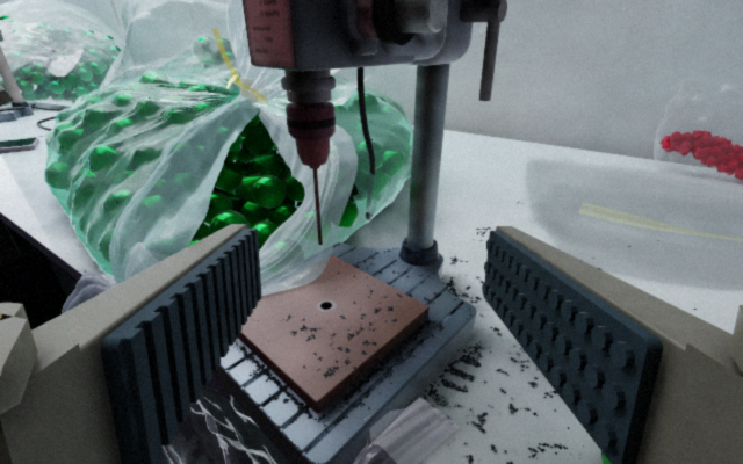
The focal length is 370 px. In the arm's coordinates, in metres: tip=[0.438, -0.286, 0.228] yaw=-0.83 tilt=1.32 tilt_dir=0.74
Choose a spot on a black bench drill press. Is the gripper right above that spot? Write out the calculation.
Black bench drill press: at (282, 45)
Where the gripper would land: below the image
Gap right in the image ≈ -0.039 m
Gap up in the image ≈ 0.107 m
Image right, in the arm's axes = (cos(yaw), sin(yaw)) = (cos(-0.83), sin(-0.83)) = (0.675, -0.738)
Image up, in the arm's axes = (-sin(yaw), cos(yaw)) = (0.738, 0.675)
Move = gap right × image right + gap up × image up = -0.039 × (0.675, -0.738) + 0.107 × (0.738, 0.675) = (0.053, 0.101) m
Target = tip + move = (0.438, -0.286) + (0.053, 0.101) = (0.491, -0.185) m
Distance to move = √(0.053² + 0.101²) = 0.114 m
Lined up (within 0.02 m)? 0.114 ≥ 0.02, so no
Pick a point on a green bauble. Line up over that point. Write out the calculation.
Green bauble: at (266, 193)
Where the gripper would land: below the image
Gap right in the image ≈ -0.110 m
Gap up in the image ≈ 0.298 m
Image right, in the arm's axes = (cos(yaw), sin(yaw)) = (cos(-0.83), sin(-0.83)) = (0.675, -0.738)
Image up, in the arm's axes = (-sin(yaw), cos(yaw)) = (0.738, 0.675)
Move = gap right × image right + gap up × image up = -0.110 × (0.675, -0.738) + 0.298 × (0.738, 0.675) = (0.146, 0.282) m
Target = tip + move = (0.438, -0.286) + (0.146, 0.282) = (0.584, -0.004) m
Distance to move = √(0.146² + 0.282²) = 0.318 m
Lined up before moving (within 0.02 m)? 0.318 ≥ 0.02, so no
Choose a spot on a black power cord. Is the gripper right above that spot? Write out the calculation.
Black power cord: at (361, 82)
Where the gripper would land: below the image
Gap right in the image ≈ -0.001 m
Gap up in the image ≈ 0.270 m
Image right, in the arm's axes = (cos(yaw), sin(yaw)) = (cos(-0.83), sin(-0.83)) = (0.675, -0.738)
Image up, in the arm's axes = (-sin(yaw), cos(yaw)) = (0.738, 0.675)
Move = gap right × image right + gap up × image up = -0.001 × (0.675, -0.738) + 0.270 × (0.738, 0.675) = (0.199, 0.183) m
Target = tip + move = (0.438, -0.286) + (0.199, 0.183) = (0.637, -0.103) m
Distance to move = √(0.199² + 0.183²) = 0.270 m
Lined up (within 0.02 m)? 0.270 ≥ 0.02, so no
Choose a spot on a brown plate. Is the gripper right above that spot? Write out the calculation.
Brown plate: at (315, 363)
Where the gripper would land: below the image
Gap right in the image ≈ -0.033 m
Gap up in the image ≈ 0.076 m
Image right, in the arm's axes = (cos(yaw), sin(yaw)) = (cos(-0.83), sin(-0.83)) = (0.675, -0.738)
Image up, in the arm's axes = (-sin(yaw), cos(yaw)) = (0.738, 0.675)
Move = gap right × image right + gap up × image up = -0.033 × (0.675, -0.738) + 0.076 × (0.738, 0.675) = (0.034, 0.076) m
Target = tip + move = (0.438, -0.286) + (0.034, 0.076) = (0.472, -0.210) m
Distance to move = √(0.034² + 0.076²) = 0.083 m
Lined up (within 0.02 m)? 0.083 ≥ 0.02, so no
